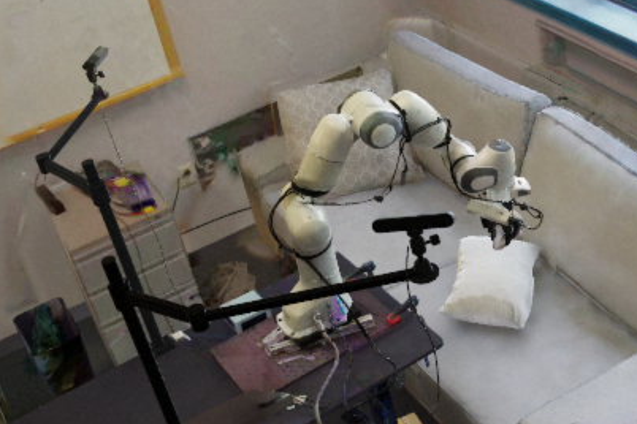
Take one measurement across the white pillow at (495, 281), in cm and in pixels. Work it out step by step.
True span ~ 24.4 cm
Opposite edges: (458, 275), (532, 288)
Apparent span = sqrt((532 - 458)**2 + (288 - 275)**2) = 75 px
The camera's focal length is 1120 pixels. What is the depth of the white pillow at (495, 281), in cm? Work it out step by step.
Distance from the camera = focal length * true span / apparent span = 1120 * 24.4 / 75 = 364.4 cm
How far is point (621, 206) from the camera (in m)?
3.519
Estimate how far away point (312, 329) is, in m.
3.168
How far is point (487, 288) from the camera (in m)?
3.566
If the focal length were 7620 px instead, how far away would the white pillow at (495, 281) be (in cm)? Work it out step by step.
Distance from the camera = focal length * true span / apparent span = 7620 * 24.4 / 75 = 2479.0 cm
